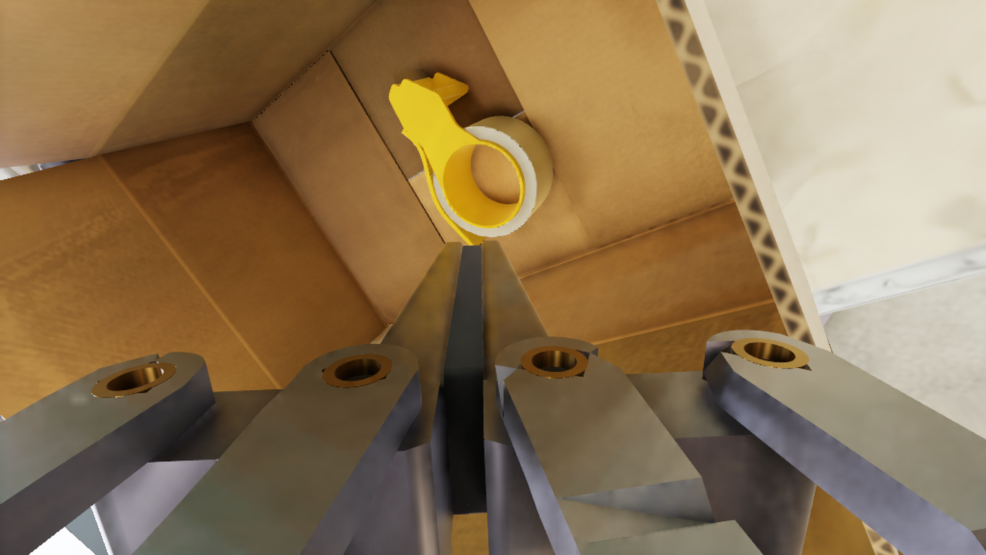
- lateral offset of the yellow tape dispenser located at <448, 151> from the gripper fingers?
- 2.4 cm to the left
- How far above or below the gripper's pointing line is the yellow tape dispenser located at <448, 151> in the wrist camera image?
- 2.4 cm up
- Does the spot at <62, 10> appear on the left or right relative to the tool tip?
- left
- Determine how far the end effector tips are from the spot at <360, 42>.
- 39.7 cm
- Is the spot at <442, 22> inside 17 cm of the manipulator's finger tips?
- no
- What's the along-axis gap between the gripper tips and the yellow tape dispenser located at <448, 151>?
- 28.3 cm
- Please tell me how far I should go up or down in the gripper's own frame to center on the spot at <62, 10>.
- 9.5 cm up
